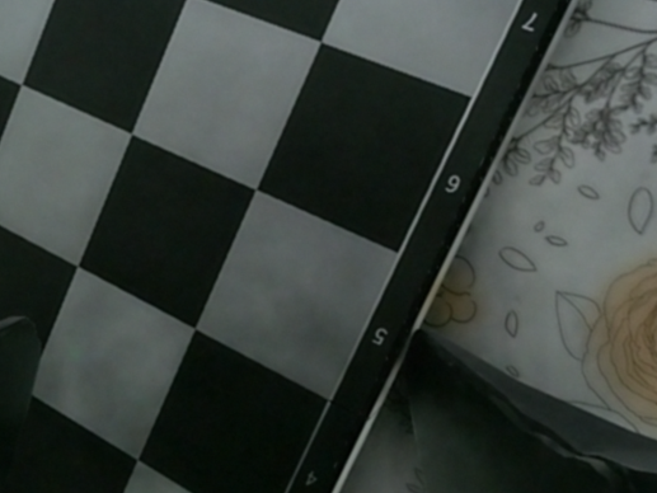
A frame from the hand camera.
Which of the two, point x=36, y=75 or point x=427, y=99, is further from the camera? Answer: point x=36, y=75
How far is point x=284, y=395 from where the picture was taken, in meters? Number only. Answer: 0.150
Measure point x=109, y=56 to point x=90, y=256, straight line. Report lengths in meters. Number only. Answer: 0.050
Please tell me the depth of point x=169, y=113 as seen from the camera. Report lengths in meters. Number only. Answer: 0.162
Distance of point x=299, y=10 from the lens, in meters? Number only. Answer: 0.157
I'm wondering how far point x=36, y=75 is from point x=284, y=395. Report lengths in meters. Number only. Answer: 0.105
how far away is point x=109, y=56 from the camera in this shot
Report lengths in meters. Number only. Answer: 0.167
